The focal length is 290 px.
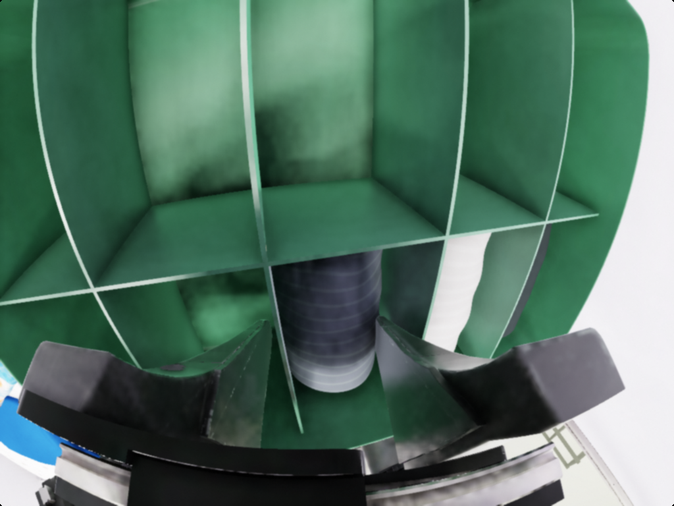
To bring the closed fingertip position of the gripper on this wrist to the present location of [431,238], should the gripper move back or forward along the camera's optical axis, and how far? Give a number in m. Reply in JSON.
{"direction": "back", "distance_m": 0.047}

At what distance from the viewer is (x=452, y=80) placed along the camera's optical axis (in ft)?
0.238

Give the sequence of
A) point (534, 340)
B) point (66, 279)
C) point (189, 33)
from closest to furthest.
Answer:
point (66, 279)
point (189, 33)
point (534, 340)

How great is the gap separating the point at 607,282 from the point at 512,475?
1.095 ft

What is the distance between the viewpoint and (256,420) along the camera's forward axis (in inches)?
4.16

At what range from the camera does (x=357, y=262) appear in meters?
0.108

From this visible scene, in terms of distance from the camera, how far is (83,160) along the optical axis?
64mm

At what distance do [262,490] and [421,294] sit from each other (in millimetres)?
103

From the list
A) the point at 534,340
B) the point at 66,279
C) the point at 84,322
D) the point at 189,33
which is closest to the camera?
the point at 66,279

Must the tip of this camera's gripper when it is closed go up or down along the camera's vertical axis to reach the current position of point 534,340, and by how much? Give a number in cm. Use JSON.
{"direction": "down", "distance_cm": 3.6}

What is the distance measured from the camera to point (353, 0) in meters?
0.101

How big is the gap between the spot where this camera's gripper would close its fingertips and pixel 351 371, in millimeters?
34

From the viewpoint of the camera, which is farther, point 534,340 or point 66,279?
point 534,340

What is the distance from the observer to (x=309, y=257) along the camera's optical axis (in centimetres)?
8.4

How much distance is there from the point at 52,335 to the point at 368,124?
0.192 meters

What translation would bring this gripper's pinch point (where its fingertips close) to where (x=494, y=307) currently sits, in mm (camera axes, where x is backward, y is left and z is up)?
(-9, -100, 0)

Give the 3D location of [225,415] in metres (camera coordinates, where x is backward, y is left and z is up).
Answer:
(-0.075, 0.034, -0.050)

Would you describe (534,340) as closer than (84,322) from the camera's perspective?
No

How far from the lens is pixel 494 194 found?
0.134m

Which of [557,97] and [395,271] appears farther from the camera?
[395,271]

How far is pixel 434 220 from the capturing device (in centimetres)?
10.0

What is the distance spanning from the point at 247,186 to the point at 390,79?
0.085m

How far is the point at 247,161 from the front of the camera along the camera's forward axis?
0.130 metres

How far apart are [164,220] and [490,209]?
0.143 meters

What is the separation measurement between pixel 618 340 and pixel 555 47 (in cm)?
34.2

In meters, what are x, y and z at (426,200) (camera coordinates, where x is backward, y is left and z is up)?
(-0.103, -0.033, 0.019)

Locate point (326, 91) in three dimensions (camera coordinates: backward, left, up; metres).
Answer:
(-0.123, 0.005, 0.076)
